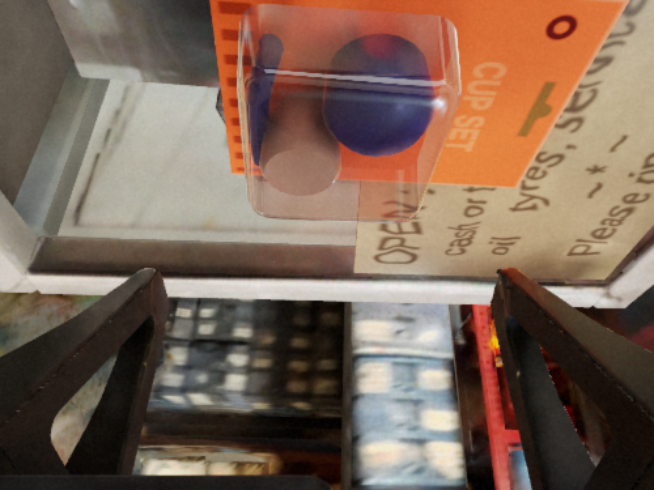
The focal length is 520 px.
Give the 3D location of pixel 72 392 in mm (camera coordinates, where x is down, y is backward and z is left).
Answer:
(27, -95, 46)

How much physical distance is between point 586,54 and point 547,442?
0.118m

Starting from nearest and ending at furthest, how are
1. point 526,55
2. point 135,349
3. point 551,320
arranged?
point 551,320, point 135,349, point 526,55

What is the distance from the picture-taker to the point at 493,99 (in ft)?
0.589

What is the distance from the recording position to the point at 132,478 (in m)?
0.066

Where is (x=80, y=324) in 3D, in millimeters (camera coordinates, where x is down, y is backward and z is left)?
(16, -106, 50)

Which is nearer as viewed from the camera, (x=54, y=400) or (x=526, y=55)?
(x=54, y=400)

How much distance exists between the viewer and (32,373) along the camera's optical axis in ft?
0.291

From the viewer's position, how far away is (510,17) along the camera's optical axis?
0.153 metres

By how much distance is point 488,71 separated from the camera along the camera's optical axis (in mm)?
169

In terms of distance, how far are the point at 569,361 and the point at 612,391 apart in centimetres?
1.5

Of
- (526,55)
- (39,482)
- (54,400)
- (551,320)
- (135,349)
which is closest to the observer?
(39,482)

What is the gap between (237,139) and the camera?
196 mm

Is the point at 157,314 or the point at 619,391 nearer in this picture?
the point at 619,391

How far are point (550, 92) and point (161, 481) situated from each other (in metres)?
0.168

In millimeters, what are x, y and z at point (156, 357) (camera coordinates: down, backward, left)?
(30, -137, 45)

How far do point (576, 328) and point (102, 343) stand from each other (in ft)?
0.315

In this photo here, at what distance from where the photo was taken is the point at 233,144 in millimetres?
198

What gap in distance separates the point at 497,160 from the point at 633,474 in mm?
143

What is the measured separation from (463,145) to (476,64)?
0.038m

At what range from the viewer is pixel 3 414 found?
0.078m

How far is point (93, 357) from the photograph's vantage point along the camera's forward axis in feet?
0.336

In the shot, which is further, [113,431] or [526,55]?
[526,55]
